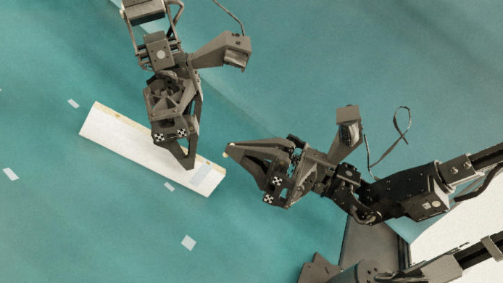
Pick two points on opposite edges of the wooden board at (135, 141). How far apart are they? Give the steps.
Actual size ≈ 22.0 cm
Opposite edges: (87, 117), (218, 183)
Apparent size = √((218 − 87)² + (183 − 117)²) = 147 px
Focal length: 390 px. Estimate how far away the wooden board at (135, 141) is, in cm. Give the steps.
Depth = focal length × actual size ÷ apparent size = 390 × 22.0 ÷ 147 = 58.4 cm
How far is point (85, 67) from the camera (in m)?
0.712
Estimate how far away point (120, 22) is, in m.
0.943
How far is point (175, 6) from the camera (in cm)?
94.0
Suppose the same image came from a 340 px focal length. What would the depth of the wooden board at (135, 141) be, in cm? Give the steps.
Depth = focal length × actual size ÷ apparent size = 340 × 22.0 ÷ 147 = 50.9 cm
